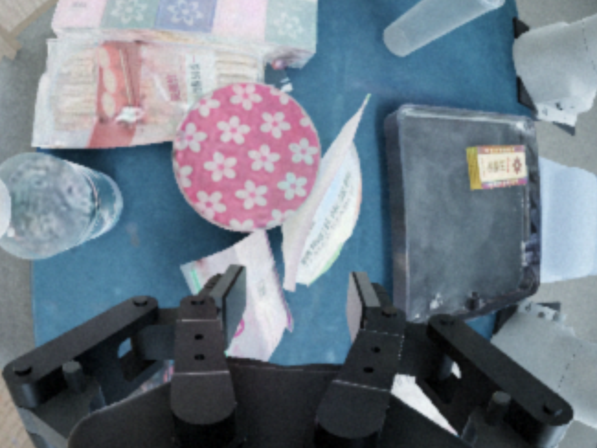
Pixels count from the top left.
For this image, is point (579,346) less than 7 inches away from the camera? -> no
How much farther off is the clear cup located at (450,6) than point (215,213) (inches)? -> 5.1 inches
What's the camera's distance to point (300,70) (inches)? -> 14.6 inches
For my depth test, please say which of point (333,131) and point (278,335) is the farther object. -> point (333,131)
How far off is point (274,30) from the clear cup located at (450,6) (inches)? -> 7.0 inches
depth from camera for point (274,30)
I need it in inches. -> 12.2 inches
